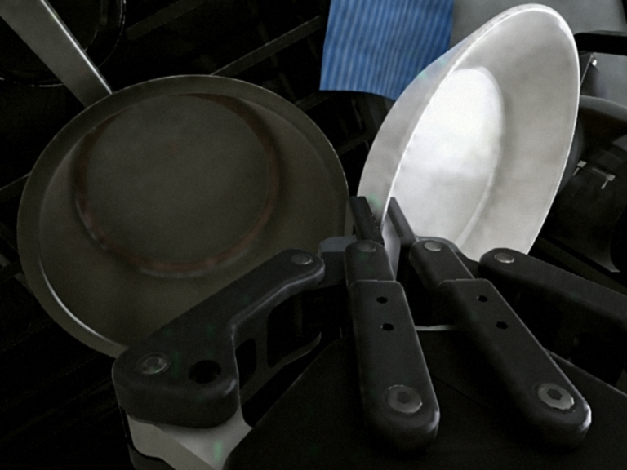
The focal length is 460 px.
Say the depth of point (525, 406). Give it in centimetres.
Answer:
7.4 cm, roughly.
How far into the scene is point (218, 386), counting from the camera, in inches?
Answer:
Roughly 3.2 in from the viewpoint.
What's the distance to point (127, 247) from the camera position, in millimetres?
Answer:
It's about 362 mm away.
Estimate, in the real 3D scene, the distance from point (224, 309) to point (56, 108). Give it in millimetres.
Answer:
Looks like 341 mm.
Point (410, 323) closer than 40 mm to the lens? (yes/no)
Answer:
No.
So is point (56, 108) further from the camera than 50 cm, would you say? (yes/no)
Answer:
No.
